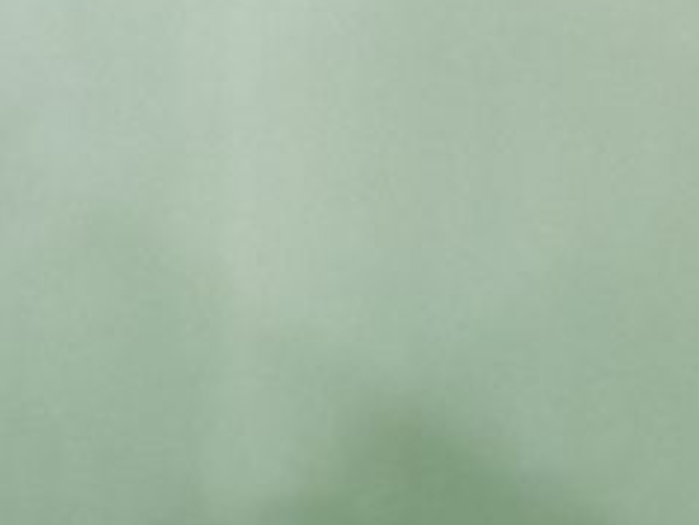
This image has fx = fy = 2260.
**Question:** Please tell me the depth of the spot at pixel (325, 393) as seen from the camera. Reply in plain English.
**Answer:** The camera is 0.154 metres from the spot at pixel (325, 393).

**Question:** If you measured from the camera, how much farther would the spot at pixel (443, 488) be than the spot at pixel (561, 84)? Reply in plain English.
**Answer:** Looks like 0.025 metres.

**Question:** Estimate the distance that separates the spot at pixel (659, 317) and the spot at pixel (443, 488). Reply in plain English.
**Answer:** Straight line: 0.025 metres.

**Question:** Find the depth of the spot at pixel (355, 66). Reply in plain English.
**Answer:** Approximately 0.136 metres.

